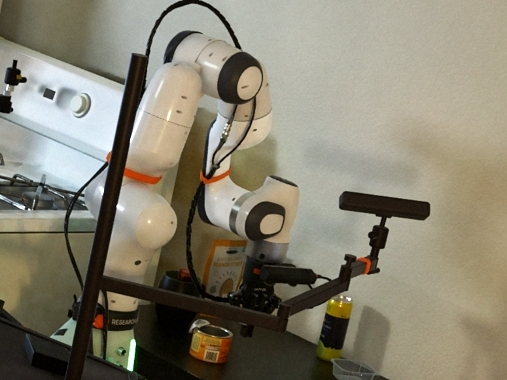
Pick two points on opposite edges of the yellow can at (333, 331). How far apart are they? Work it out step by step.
Physical size: about 15.4 cm
Endpoints: (326, 361), (342, 295)
Size in pixels = sqrt((342 - 326)^2 + (361 - 295)^2) = 68 px
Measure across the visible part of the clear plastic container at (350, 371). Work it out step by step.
Physical size: about 10.6 cm
Endpoints: (333, 370), (380, 375)
Size in pixels = sqrt((380 - 333)^2 + (375 - 370)^2) = 47 px
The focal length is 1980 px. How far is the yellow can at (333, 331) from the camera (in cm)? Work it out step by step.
Depth = focal length * physical size / size in pixels = 1980 * 15.4 / 68 = 448.4 cm
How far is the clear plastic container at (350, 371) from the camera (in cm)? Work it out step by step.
Depth = focal length * physical size / size in pixels = 1980 * 10.6 / 47 = 446.6 cm
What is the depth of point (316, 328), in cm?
461.1
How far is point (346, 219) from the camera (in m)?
4.539
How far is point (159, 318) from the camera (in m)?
4.518
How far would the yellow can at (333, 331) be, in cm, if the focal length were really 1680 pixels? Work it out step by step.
Depth = focal length * physical size / size in pixels = 1680 * 15.4 / 68 = 380.5 cm
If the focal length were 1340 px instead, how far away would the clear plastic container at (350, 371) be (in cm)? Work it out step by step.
Depth = focal length * physical size / size in pixels = 1340 * 10.6 / 47 = 302.2 cm
